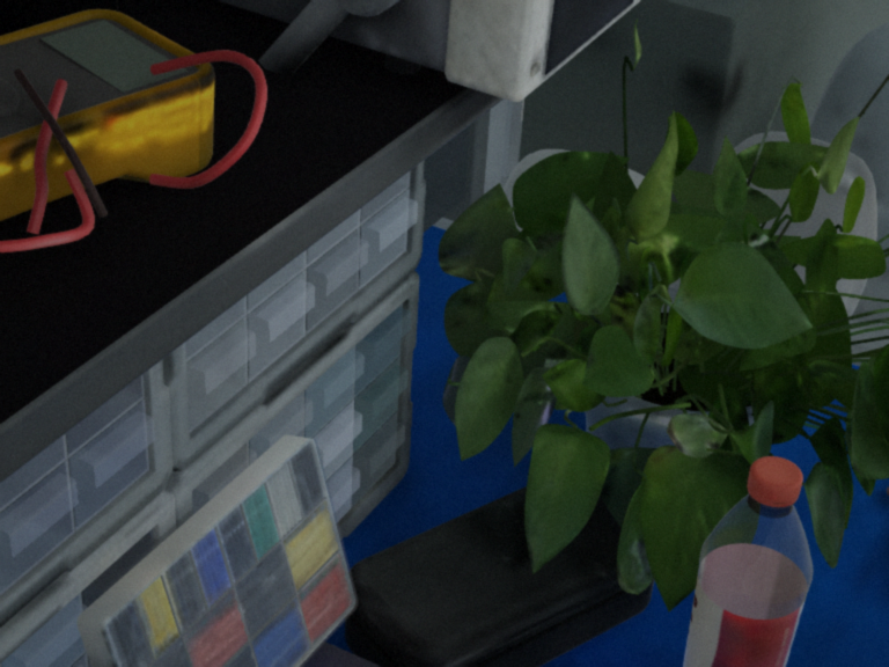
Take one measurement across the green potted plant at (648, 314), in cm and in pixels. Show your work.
Physical size ≈ 29.0 cm
Opposite edges: (444, 314), (867, 314)
Size in the image = 867 − 444 = 423 px
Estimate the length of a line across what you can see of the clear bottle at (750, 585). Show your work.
Physical size ≈ 6.4 cm
Opposite edges: (697, 577), (806, 594)
Size in the image = √((806 − 697)² + (594 − 577)²) = 110 px
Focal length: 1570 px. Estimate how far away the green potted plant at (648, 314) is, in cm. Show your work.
Distance = focal length × physical size ÷ size in the image = 1570 × 29.0 ÷ 423 = 107.6 cm
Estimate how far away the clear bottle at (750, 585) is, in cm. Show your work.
Distance = focal length × physical size ÷ size in the image = 1570 × 6.4 ÷ 110 = 91.3 cm
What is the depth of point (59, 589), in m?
0.841
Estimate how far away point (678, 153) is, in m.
1.090
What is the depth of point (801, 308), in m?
1.072
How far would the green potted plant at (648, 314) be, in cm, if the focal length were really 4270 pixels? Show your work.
Distance = focal length × physical size ÷ size in the image = 4270 × 29.0 ÷ 423 = 292.7 cm
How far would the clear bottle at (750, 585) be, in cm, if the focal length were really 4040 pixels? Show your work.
Distance = focal length × physical size ÷ size in the image = 4040 × 6.4 ÷ 110 = 235.1 cm
